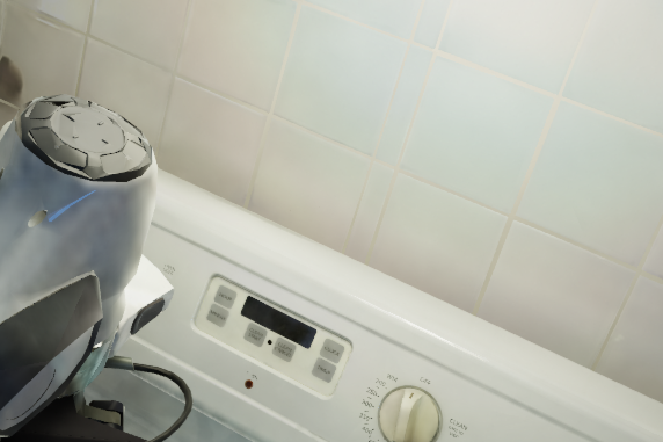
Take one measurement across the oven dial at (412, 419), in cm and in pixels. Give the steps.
Physical size ≈ 5.0 cm
Edge pixels: (380, 419), (439, 419)
Size in the image = 439 - 380 = 59 px
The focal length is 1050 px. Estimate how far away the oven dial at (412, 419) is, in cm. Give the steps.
Depth = focal length × physical size / size in the image = 1050 × 5.0 / 59 = 89.0 cm
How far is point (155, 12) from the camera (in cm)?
102.7
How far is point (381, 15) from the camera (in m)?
0.912
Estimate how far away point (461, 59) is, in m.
0.887
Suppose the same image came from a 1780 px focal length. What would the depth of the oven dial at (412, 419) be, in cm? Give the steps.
Depth = focal length × physical size / size in the image = 1780 × 5.0 / 59 = 150.8 cm
